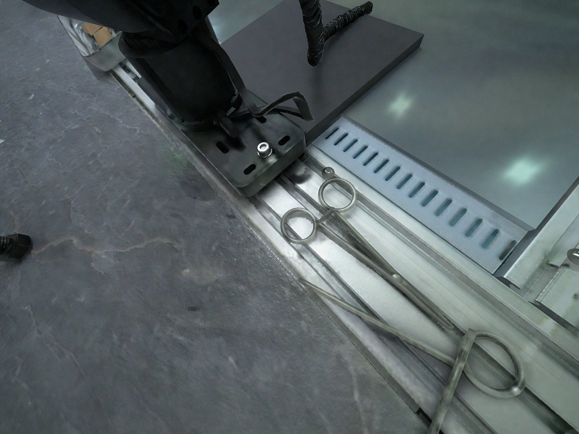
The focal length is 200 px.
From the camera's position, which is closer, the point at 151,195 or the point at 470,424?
the point at 470,424

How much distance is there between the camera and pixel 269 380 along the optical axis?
128 mm

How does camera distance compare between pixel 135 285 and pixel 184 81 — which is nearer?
pixel 184 81

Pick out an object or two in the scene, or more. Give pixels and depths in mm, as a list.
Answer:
- black screw [11, 244]: 187 mm
- metal forceps [409, 291]: 129 mm

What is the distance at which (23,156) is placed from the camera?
25.3 centimetres

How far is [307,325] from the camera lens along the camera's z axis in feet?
0.45

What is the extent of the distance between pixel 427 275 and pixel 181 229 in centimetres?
19.4

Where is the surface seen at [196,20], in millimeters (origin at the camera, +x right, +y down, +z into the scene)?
(-53, -113, 116)

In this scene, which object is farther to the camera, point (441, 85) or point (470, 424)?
point (441, 85)

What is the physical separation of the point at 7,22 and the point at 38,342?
2.351ft

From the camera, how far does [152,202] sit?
19.5 cm

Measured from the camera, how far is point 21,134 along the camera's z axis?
0.891 feet

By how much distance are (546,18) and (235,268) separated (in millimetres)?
372

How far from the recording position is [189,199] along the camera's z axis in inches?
7.45

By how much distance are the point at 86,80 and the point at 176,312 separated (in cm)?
37.5

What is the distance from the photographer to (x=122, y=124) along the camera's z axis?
246 mm

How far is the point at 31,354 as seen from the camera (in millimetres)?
158

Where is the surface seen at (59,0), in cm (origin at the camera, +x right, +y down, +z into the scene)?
(-9.6, -9.1, 8.5)
